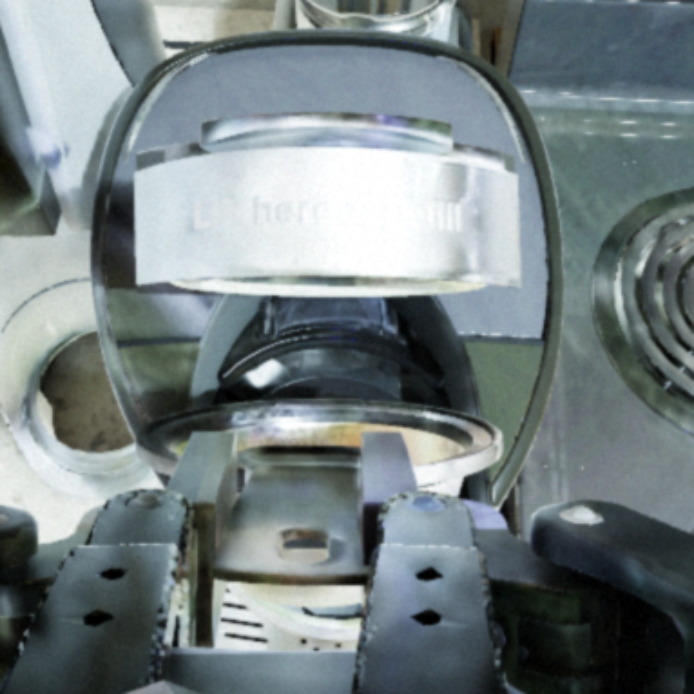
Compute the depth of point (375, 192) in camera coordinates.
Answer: About 19.0 cm.
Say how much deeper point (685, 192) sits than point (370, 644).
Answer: About 54.5 cm.
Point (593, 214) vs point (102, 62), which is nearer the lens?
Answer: Point (102, 62).
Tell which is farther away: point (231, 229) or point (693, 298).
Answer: Point (693, 298).
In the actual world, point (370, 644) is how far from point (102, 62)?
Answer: About 30.4 cm.
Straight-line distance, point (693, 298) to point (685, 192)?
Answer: About 8.5 cm.
